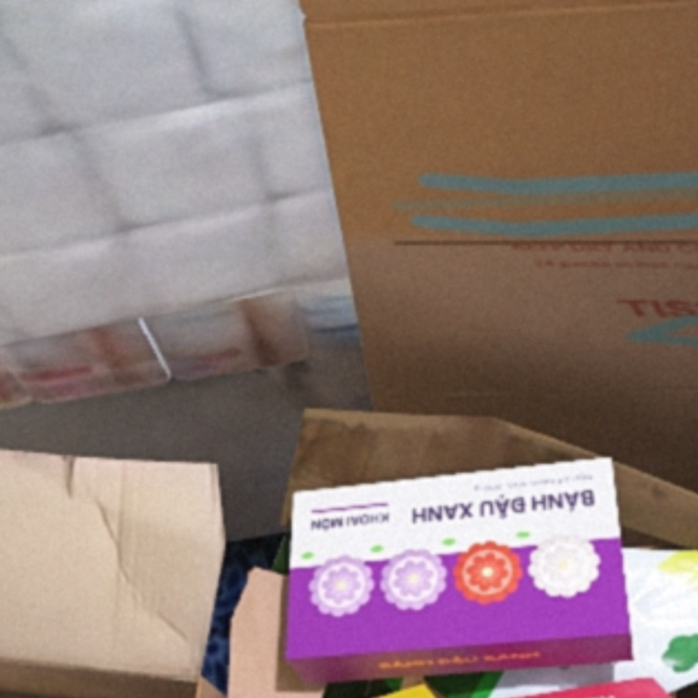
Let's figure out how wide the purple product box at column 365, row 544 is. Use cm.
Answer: I'd estimate 14.2 cm.
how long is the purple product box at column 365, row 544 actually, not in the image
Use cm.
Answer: About 23.3 cm.
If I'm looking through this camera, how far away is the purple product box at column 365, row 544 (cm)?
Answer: Its depth is about 80.6 cm.
